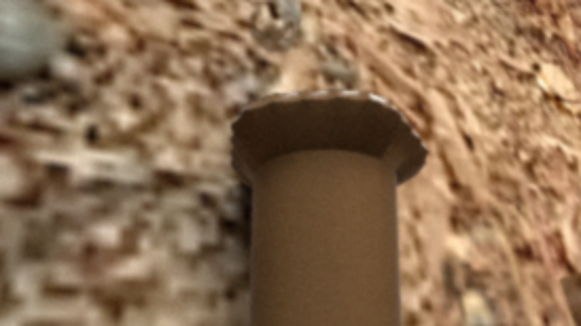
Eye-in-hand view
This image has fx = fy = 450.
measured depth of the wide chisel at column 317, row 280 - 8.6 cm
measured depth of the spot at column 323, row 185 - 9.5 cm
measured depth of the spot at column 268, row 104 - 9.8 cm
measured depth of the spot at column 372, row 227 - 9.3 cm
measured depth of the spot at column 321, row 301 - 8.4 cm
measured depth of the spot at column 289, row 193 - 9.6 cm
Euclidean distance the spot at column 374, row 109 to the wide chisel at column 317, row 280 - 3.8 cm
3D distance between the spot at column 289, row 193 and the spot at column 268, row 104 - 1.9 cm
